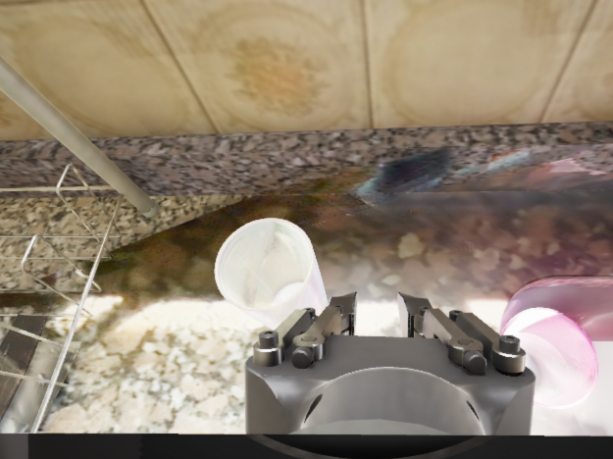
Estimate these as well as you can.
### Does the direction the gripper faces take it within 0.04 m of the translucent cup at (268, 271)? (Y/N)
N

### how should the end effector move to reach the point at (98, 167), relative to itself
About 0.248 m to the left, 0.084 m up and 0.111 m forward.

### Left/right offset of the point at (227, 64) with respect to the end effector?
Probably 0.119 m to the left.

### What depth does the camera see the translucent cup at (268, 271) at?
I'd say 0.335 m.

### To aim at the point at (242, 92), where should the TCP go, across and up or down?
Shift 0.114 m to the left and 0.147 m up.

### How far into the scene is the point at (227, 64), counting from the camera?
Roughly 0.309 m from the viewpoint.

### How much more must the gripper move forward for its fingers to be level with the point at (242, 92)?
Roughly 0.110 m.

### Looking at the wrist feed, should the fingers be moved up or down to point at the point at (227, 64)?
Head up to aim at the point at (227, 64).

